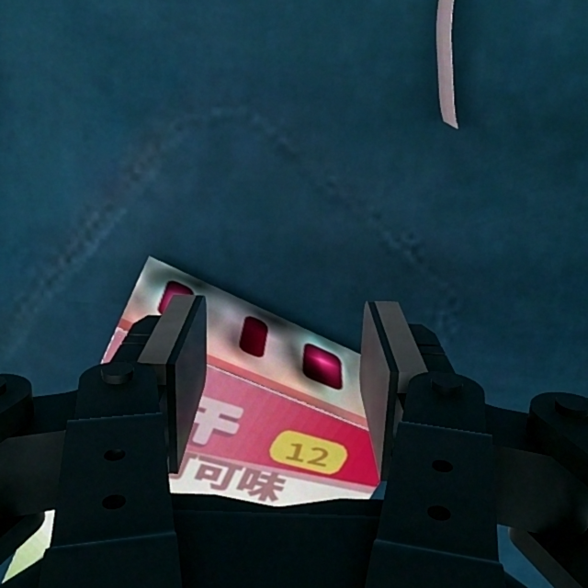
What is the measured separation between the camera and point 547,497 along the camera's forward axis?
10.6 centimetres

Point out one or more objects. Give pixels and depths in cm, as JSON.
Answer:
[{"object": "pink strip", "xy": [444, 29], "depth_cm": 21.6}]

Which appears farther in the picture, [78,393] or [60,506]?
[78,393]

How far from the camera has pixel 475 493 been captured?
7.8cm

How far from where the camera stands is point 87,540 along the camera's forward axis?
2.71 inches

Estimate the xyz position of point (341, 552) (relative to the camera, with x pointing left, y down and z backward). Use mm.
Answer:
(-5, 29, -77)

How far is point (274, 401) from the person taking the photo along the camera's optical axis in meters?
0.223

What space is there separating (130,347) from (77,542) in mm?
68

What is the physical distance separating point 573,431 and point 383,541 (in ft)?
0.148

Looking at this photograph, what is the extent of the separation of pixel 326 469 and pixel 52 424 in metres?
0.139

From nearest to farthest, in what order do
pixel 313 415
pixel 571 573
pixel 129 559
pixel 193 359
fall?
pixel 129 559, pixel 571 573, pixel 193 359, pixel 313 415

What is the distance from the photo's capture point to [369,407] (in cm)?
14.3

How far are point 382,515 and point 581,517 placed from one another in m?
0.049

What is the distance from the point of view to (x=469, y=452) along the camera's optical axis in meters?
0.086

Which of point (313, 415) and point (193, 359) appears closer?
point (193, 359)

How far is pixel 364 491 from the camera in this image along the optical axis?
23.6cm

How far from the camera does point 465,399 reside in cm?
10.9

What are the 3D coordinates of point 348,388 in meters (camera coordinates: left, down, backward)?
(-0.019, 0.032, -0.241)
